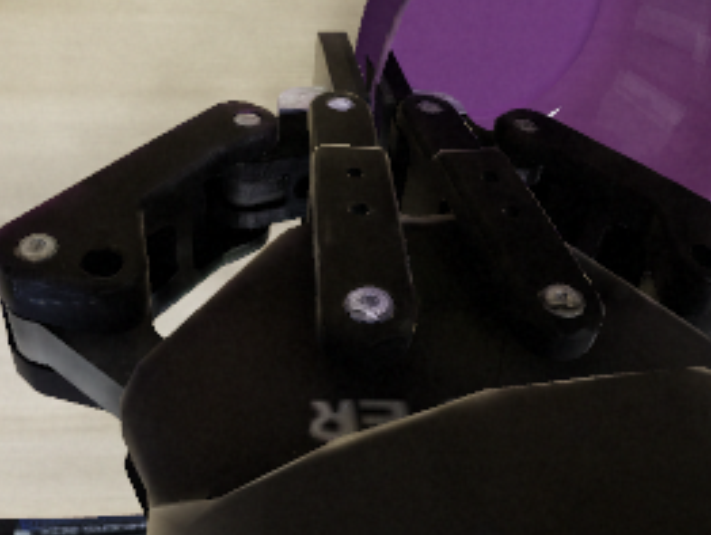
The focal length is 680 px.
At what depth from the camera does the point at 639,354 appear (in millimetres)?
88

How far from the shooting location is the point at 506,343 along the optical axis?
0.284ft

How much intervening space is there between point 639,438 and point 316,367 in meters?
0.043

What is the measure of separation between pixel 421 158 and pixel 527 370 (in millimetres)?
48

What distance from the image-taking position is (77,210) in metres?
0.093

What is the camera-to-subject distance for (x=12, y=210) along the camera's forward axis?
218 mm

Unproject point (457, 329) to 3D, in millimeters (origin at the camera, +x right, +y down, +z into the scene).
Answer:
(13, 8, 88)

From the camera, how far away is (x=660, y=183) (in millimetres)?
117

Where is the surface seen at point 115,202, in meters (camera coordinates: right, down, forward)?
(-0.035, -0.009, 0.095)

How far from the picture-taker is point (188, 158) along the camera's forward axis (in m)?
0.106

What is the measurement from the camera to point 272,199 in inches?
5.06

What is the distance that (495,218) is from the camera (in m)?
0.097

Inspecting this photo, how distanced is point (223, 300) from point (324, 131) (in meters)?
0.041

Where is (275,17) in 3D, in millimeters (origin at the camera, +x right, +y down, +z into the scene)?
(-25, -80, 207)

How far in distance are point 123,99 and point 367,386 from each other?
16.3 centimetres

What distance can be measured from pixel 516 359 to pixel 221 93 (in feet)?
0.535

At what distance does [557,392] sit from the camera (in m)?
0.048
